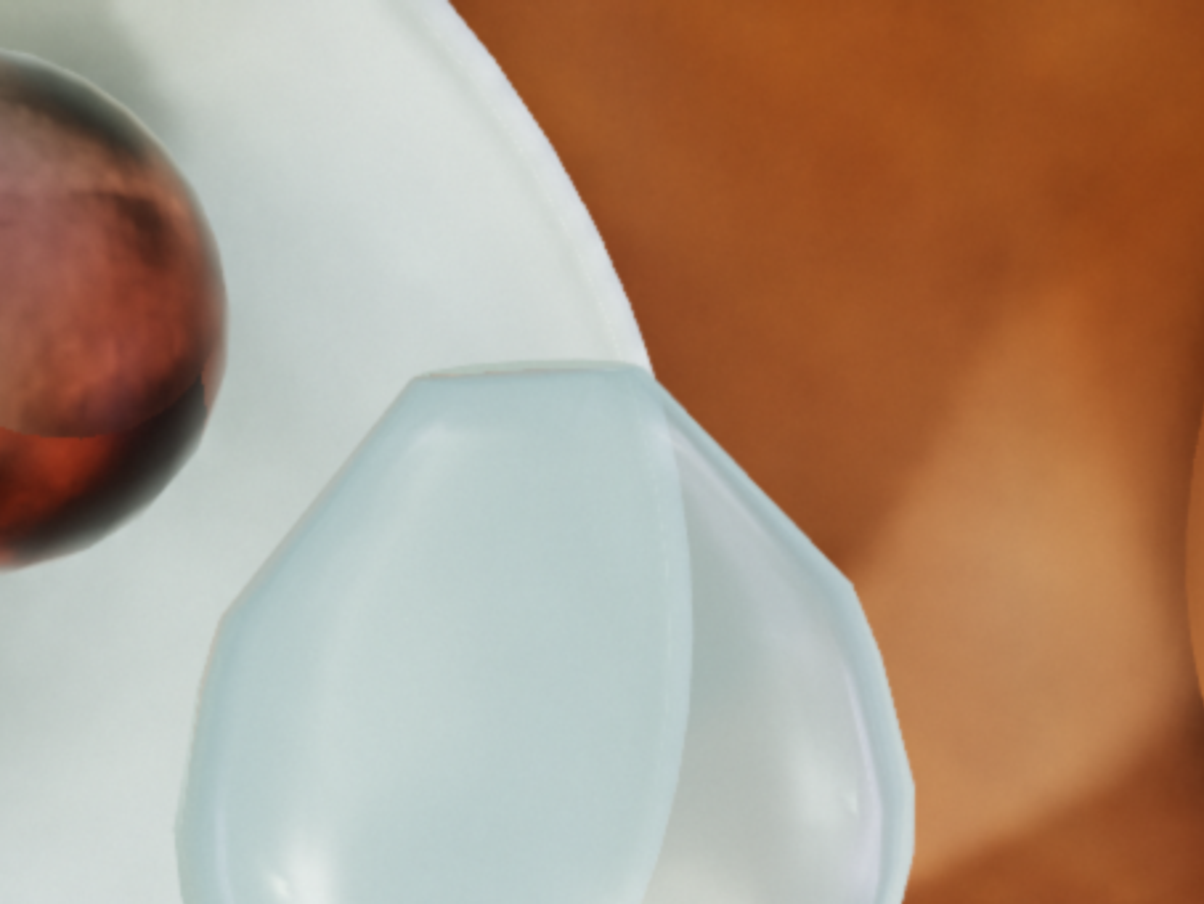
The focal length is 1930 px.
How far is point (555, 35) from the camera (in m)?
0.199
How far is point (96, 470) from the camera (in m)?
0.163
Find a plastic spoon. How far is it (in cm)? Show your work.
Pixel: (497, 783)
Edge pixels: (175, 815), (914, 815)
Apparent span = 914 - 175 = 739 px
Actual span ~ 3.5 cm
Distance from the camera = focal length * actual span / apparent span = 1930 * 3.5 / 739 = 9.1 cm
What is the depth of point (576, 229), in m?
0.153
